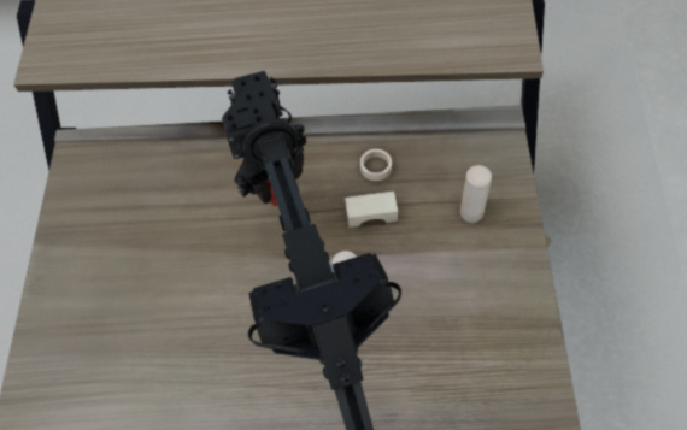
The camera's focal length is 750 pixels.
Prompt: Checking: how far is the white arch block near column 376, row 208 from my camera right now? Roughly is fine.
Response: 92 cm

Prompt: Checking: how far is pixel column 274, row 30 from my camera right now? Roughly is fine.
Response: 93 cm

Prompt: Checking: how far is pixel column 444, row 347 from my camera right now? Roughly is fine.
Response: 86 cm

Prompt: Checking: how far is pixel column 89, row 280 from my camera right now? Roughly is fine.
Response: 92 cm

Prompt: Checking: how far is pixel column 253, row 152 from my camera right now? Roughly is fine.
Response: 69 cm

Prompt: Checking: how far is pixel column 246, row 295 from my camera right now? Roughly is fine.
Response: 90 cm

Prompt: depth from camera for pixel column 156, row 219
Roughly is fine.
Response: 95 cm

